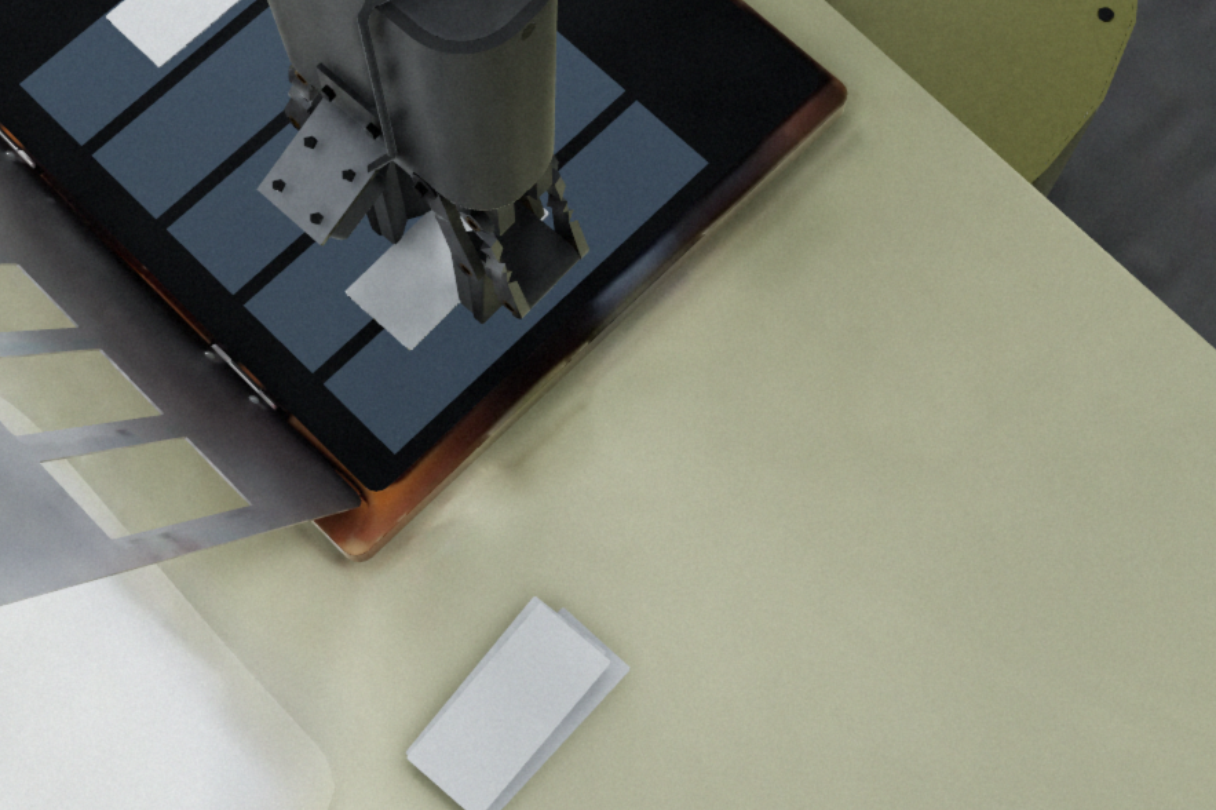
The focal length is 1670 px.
Guess the length of the white card located at 495,729.
75 mm

Planning a pinch grasp: is the white card located at 495,729 narrower than the 18 mm finger gap? Reply YES or NO.
NO

distance camera the white card located at 495,729
603 mm

What's the 3D distance the white card located at 495,729 to the hinged fixture located at 672,33?
291 mm

